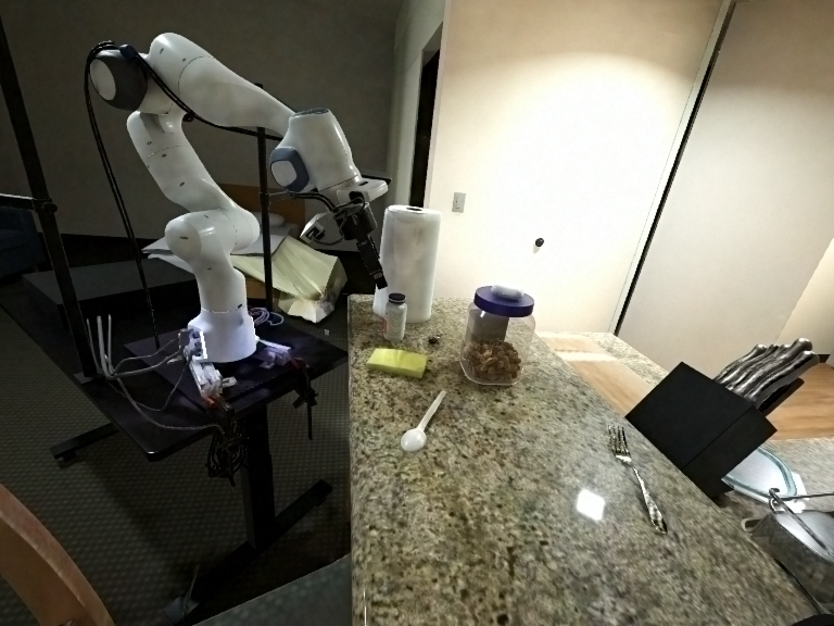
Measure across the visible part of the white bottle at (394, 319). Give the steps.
True size ≈ 9.6 cm
Edges: (392, 341), (396, 301)
Size in pixels = √((396 - 392)² + (341 - 301)²) = 40 px
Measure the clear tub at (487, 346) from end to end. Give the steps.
True size ≈ 13.4 cm
Edges: (461, 339), (528, 354)
Size in pixels = √((528 - 461)² + (354 - 339)²) = 69 px
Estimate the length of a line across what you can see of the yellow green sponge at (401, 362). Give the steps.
True size ≈ 11.2 cm
Edges: (370, 357), (424, 367)
Size in pixels = √((424 - 370)² + (367 - 357)²) = 55 px
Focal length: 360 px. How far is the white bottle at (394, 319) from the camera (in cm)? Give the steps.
Distance from the camera = focal length × true size / size in pixels = 360 × 9.6 / 40 = 86.4 cm
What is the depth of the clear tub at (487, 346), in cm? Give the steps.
Distance from the camera = focal length × true size / size in pixels = 360 × 13.4 / 69 = 69.9 cm
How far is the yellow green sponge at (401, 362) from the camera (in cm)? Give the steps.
Distance from the camera = focal length × true size / size in pixels = 360 × 11.2 / 55 = 73.3 cm
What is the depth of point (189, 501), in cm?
143.6
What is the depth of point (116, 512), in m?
1.365
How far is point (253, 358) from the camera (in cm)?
108.7
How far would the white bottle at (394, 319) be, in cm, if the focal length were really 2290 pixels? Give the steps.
Distance from the camera = focal length × true size / size in pixels = 2290 × 9.6 / 40 = 549.6 cm
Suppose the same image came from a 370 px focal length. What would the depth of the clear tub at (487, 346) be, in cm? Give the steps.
Distance from the camera = focal length × true size / size in pixels = 370 × 13.4 / 69 = 71.9 cm
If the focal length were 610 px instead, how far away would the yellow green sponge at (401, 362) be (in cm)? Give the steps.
Distance from the camera = focal length × true size / size in pixels = 610 × 11.2 / 55 = 124.2 cm
